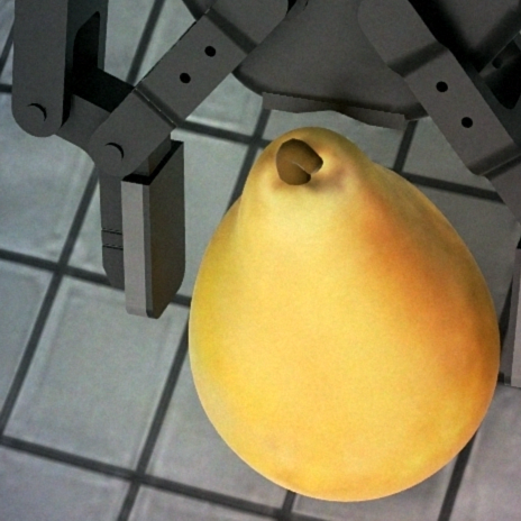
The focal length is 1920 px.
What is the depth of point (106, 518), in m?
0.466
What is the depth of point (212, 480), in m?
0.467
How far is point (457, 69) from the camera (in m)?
0.381
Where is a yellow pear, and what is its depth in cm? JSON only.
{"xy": [374, 311], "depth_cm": 40.0}
